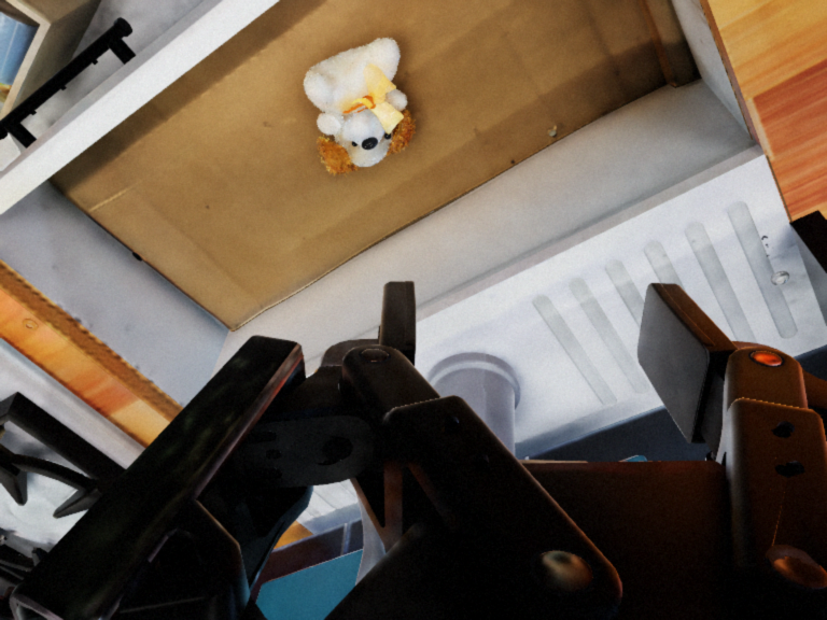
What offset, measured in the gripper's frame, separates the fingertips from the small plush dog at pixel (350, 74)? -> 60 millimetres left, 41 millimetres up and 178 millimetres forward, gripper frame.
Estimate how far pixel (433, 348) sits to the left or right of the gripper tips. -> Estimate: 19 millimetres left.
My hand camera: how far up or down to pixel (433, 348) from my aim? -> 86 millimetres down in the tool frame.
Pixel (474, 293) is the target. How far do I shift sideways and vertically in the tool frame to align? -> To center pixel (474, 293) on the tool axis, the gripper moves 1 millimetre left and 53 millimetres down.
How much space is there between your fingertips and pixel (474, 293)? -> My estimate: 144 millimetres.
